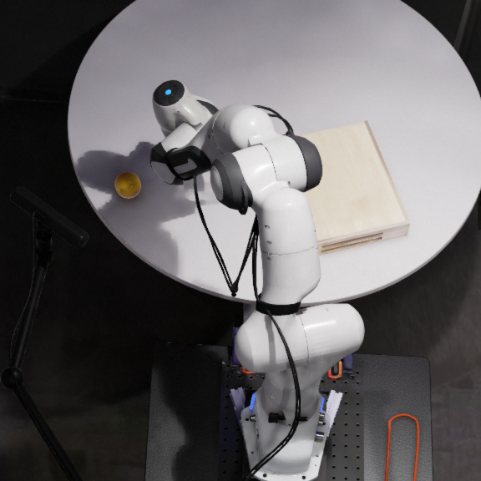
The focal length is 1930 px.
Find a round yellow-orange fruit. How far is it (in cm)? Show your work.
Location: (124, 181)
Opposite edges: (115, 185), (141, 185)
Size in the image = 141 - 115 = 26 px
True size ≈ 5.9 cm
Depth = focal length · true size / size in the image = 1930 · 5.9 / 26 = 438.0 cm
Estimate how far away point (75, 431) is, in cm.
492.6
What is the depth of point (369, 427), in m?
4.088
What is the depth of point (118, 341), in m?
5.082
